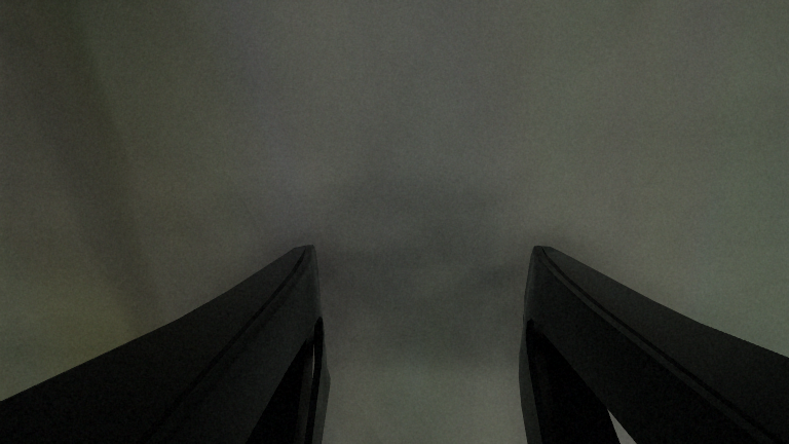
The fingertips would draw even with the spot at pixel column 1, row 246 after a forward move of 1 inch.
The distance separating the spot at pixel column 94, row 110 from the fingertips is 3 inches.
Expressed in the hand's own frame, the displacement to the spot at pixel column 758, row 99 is 2 inches right, 1 inch up and 1 inch forward.
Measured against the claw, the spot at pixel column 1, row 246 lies left.
